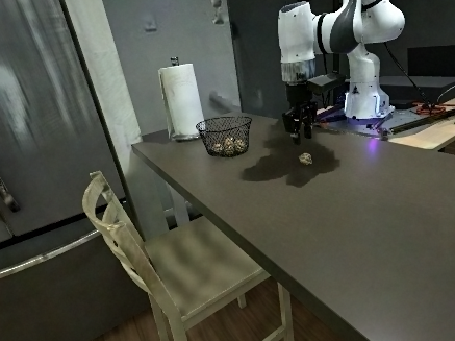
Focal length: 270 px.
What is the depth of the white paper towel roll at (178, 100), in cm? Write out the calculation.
Actual size ≈ 15.8 cm
Edge pixels: (163, 103), (198, 97)
Size in pixels = √((198 - 163)² + (103 - 97)²) = 36 px
Depth = focal length × actual size / size in pixels = 270 × 15.8 / 36 = 118.5 cm
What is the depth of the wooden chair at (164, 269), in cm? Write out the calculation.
Actual size ≈ 49.0 cm
Edge pixels: (83, 197), (213, 312)
Size in pixels = √((213 - 83)² + (312 - 197)²) = 174 px
Depth = focal length × actual size / size in pixels = 270 × 49.0 / 174 = 76.0 cm
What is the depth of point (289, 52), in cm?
68.0
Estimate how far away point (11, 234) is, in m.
1.037
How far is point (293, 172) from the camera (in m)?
0.789
